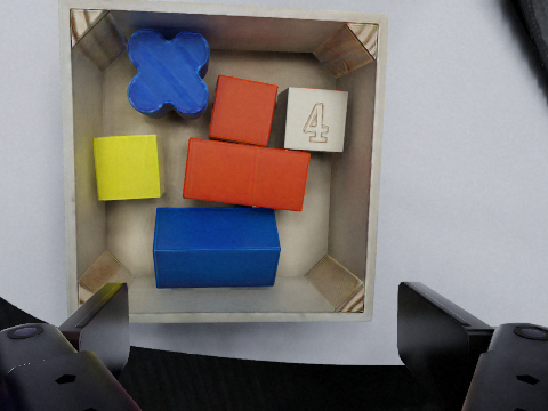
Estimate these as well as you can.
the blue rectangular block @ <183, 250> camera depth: 20.3 cm.
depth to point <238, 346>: 26.0 cm.
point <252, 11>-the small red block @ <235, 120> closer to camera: Point <252, 11>.
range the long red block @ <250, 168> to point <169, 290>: 7.2 cm.
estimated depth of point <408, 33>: 25.4 cm.
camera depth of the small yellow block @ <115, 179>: 20.6 cm.
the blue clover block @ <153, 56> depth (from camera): 19.4 cm.
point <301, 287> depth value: 23.7 cm.
